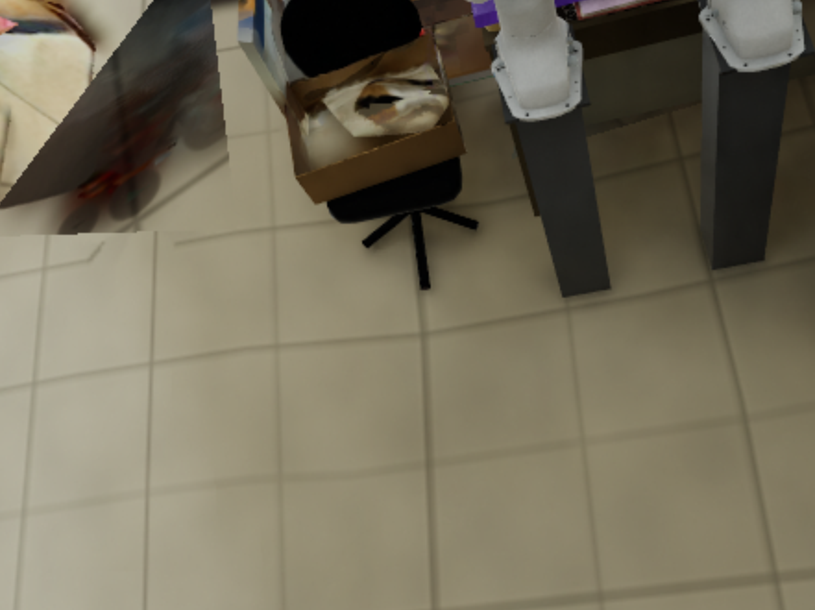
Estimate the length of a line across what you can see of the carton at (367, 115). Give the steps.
Physical size: about 33.7 cm
Edge pixels: (350, 64), (389, 178)
Apparent size = sqrt((389 - 350)^2 + (178 - 64)^2) = 120 px
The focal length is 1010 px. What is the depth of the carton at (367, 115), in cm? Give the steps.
Distance from the camera = focal length * physical size / apparent size = 1010 * 33.7 / 120 = 283.6 cm
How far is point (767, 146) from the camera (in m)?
2.319
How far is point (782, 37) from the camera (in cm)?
189.4
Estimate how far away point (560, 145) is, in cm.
226.0
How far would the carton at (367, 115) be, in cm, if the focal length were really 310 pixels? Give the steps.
Distance from the camera = focal length * physical size / apparent size = 310 * 33.7 / 120 = 87.1 cm
